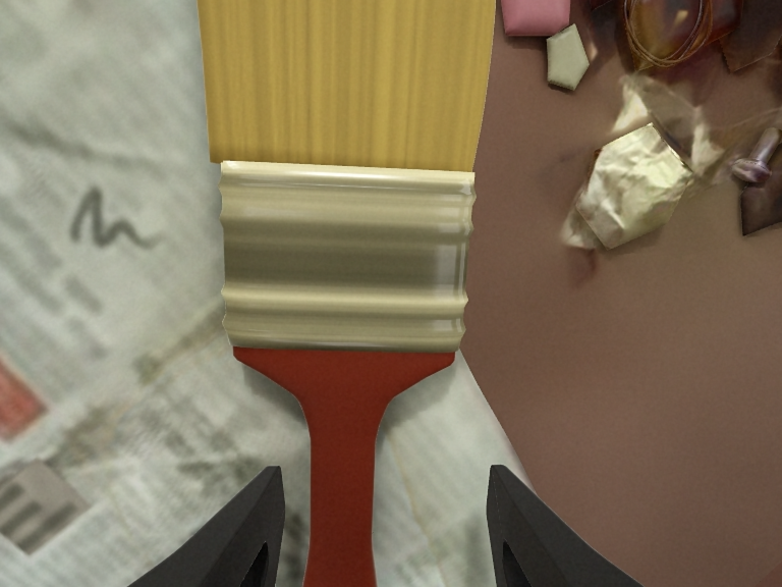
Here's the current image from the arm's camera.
(1) Figure out whether point 134,60 lies left or right of the hand.
Solution: left
(2) Which direction and how far sideways to align the fingertips with point 238,405? Say it as you would aloud.
Solution: thirty-eight millimetres left
(3) gripper to the red handled paintbrush at 351,107 move?? left right up down fwd back
Say it as you would aloud.
Solution: seven millimetres left, then seventy-seven millimetres up, then twenty-two millimetres forward
(4) to point at point 171,415 how must the gripper move in left right and up down
Say it as you would aloud.
Solution: fifty-five millimetres left, then four millimetres up
(5) From the end effector's own viewpoint, up or down to point at point 134,60?
Solution: up
